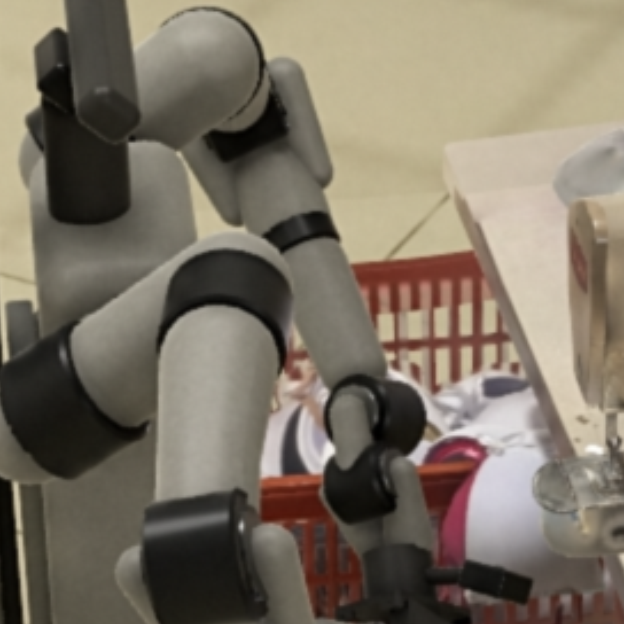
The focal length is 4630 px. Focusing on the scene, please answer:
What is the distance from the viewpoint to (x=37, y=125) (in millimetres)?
3415

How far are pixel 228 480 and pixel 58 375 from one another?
0.774 feet

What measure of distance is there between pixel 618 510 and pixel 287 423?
0.841m

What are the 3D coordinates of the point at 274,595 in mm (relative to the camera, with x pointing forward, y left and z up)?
(2959, 24, -181)

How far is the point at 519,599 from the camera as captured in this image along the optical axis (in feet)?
11.554

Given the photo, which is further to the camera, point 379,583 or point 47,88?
point 379,583

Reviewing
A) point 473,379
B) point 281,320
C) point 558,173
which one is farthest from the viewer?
point 473,379

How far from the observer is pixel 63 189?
128.26 inches

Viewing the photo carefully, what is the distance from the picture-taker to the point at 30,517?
3.365 metres

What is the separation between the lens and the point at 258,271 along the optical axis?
10.203 feet

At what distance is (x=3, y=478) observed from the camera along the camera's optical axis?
3.366 m

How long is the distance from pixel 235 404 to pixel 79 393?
18.0 centimetres

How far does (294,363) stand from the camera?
425.0 cm

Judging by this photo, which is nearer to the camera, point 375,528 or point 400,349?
point 375,528

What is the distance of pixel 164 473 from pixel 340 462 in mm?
597

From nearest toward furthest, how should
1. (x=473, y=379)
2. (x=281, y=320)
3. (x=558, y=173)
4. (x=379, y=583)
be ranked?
1. (x=281, y=320)
2. (x=379, y=583)
3. (x=558, y=173)
4. (x=473, y=379)

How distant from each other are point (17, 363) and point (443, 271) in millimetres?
1044

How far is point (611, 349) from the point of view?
3.305 m

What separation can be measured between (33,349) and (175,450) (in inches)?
9.26

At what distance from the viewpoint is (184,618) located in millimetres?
2935

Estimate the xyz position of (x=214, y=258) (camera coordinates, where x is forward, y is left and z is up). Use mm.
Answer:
(3116, 66, 36)

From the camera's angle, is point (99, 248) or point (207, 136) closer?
point (99, 248)

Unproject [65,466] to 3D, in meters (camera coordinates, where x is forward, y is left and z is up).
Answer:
(3.185, 0.170, -0.106)
